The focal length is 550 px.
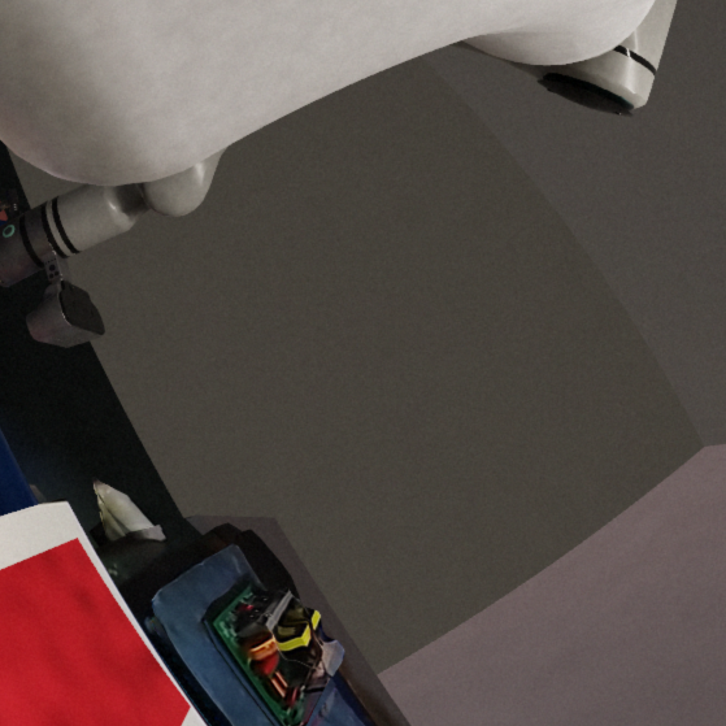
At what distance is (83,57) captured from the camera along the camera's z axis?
7.4cm

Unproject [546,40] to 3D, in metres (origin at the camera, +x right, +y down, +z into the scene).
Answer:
(0.072, -0.131, 0.189)

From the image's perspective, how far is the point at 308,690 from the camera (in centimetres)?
55.0

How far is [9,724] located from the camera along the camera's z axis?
0.14 m

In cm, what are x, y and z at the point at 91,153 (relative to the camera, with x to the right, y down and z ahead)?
(-5.6, -4.6, 10.2)

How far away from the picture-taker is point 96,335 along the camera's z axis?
1.567 feet

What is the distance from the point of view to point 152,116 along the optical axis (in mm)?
97

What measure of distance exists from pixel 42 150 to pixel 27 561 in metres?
0.21

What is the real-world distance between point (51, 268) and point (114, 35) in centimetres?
42.5

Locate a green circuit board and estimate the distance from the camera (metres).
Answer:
[247,617], 0.562 metres

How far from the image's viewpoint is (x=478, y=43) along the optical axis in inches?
8.11

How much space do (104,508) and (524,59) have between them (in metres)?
0.86

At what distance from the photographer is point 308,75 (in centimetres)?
11.3

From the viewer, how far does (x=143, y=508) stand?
2.767ft
